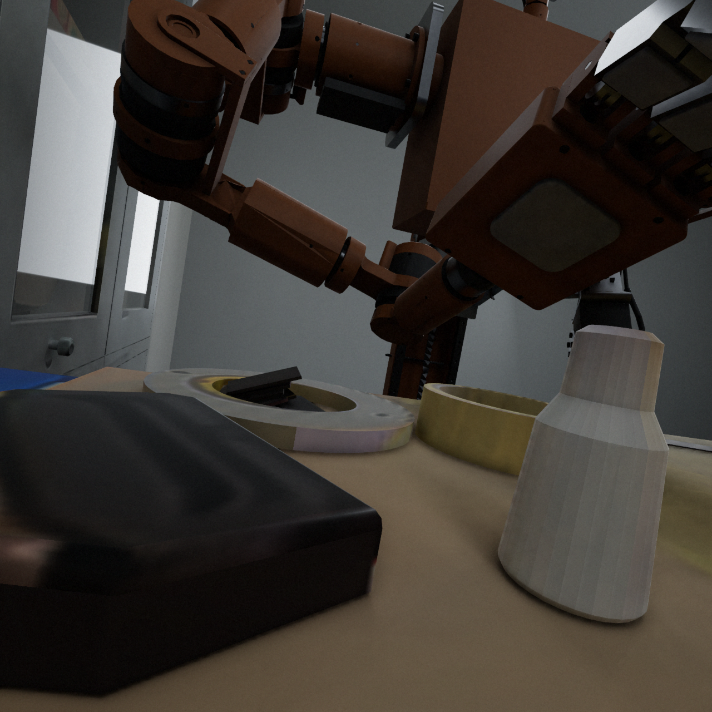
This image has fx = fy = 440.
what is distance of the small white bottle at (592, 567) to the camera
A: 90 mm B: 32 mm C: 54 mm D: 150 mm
A
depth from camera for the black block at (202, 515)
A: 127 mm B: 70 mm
B
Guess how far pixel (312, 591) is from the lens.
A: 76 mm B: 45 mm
A
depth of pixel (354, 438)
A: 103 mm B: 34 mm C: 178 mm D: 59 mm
C
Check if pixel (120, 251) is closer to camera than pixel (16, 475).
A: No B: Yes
A
